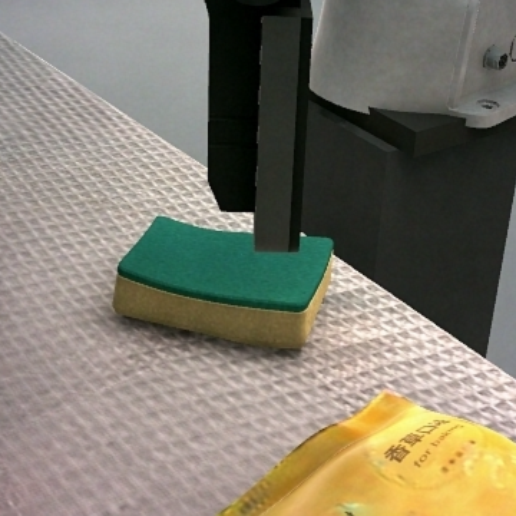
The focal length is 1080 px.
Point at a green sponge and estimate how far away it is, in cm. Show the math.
Pixel: (169, 260)
Edge pixels: (117, 269), (323, 296)
Size in pixels = √((323 − 117)² + (296 − 269)²) = 208 px
Actual size ≈ 9.9 cm
Distance from the camera = focal length × actual size ÷ size in pixels = 1080 × 9.9 ÷ 208 = 51.4 cm
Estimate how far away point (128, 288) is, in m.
0.517
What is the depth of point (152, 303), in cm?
51.7
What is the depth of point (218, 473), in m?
0.438
